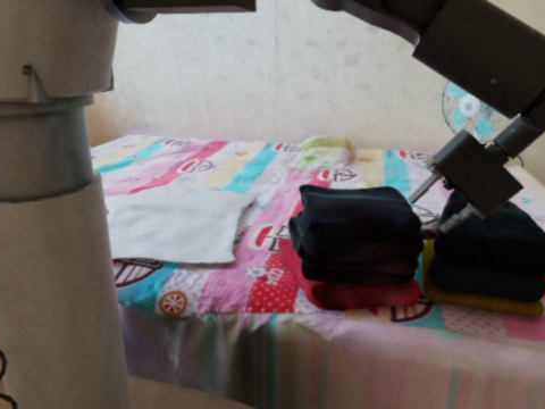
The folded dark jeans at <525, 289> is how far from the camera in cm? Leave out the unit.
82.7
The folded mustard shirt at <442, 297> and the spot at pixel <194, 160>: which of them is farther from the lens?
spot at pixel <194, 160>
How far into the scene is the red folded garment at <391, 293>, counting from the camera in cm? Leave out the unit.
86.9
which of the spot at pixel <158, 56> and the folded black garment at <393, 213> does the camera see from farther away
spot at pixel <158, 56>
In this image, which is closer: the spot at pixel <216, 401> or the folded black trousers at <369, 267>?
folded black trousers at <369, 267>
